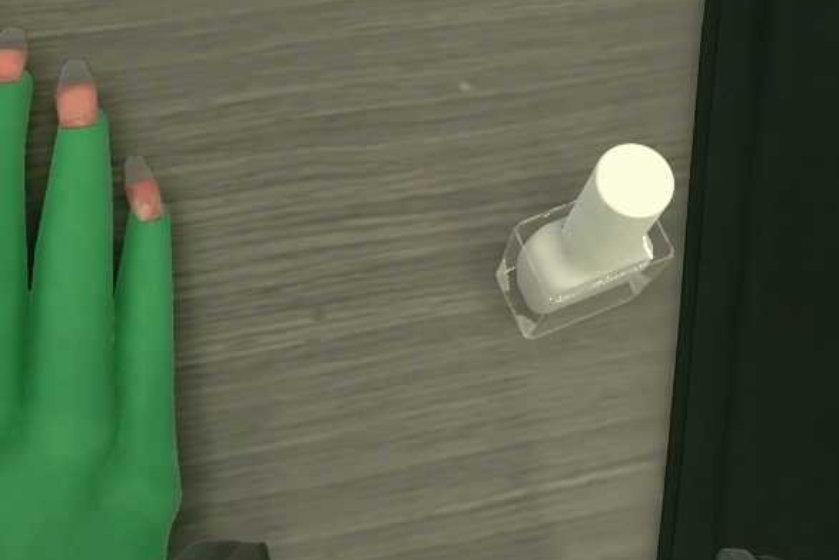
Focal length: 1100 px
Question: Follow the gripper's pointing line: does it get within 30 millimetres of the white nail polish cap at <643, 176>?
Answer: no

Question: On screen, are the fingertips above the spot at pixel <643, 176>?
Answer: no

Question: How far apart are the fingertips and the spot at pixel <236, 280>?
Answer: 163 millimetres

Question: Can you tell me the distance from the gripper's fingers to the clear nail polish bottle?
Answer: 132 millimetres

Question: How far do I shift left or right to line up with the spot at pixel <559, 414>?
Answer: right: 20 millimetres

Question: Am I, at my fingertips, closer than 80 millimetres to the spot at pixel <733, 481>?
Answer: no

